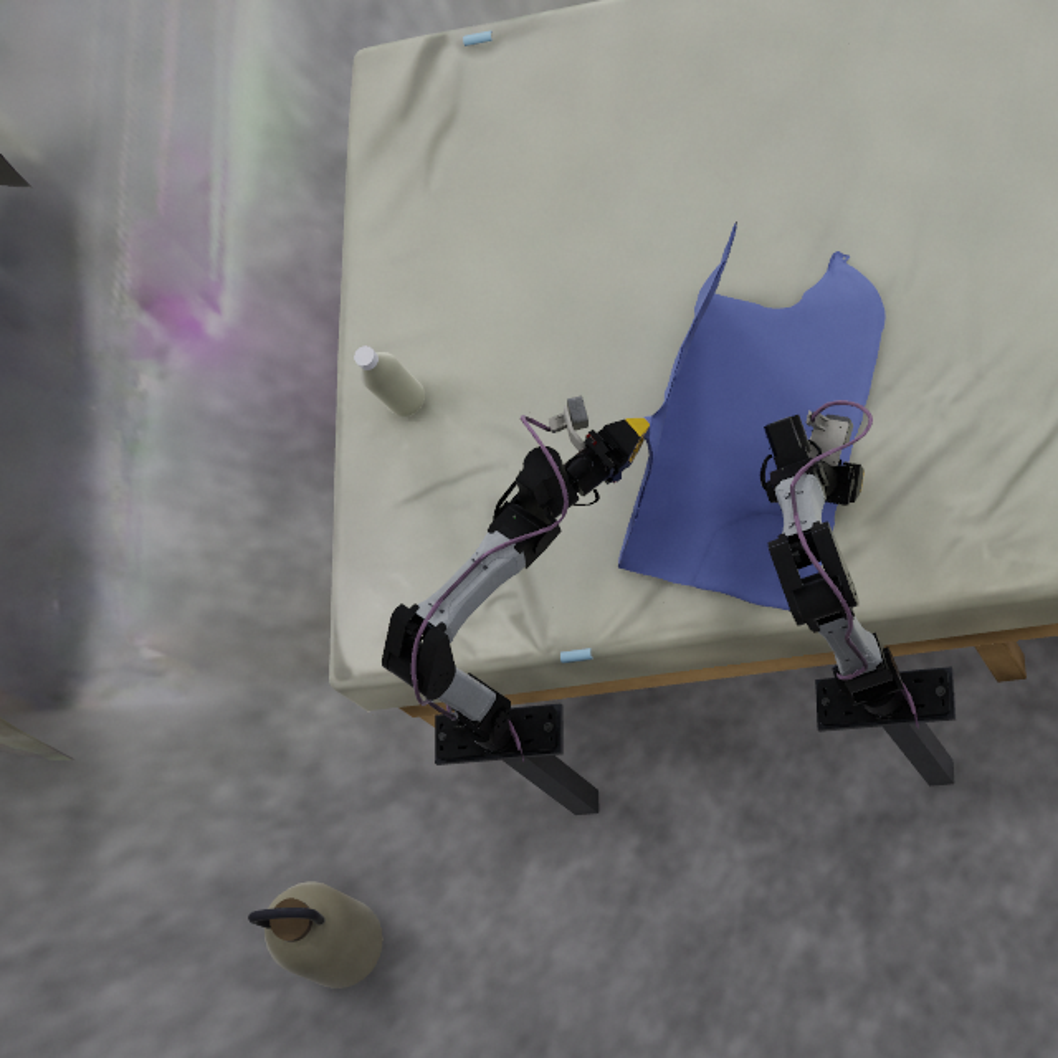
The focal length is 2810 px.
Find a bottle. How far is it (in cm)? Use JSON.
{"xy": [377, 371], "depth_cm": 453.2}
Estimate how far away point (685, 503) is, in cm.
446.1
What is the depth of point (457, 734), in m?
4.454
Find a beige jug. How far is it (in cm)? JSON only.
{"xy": [349, 936], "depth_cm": 476.7}
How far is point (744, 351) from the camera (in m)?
4.511
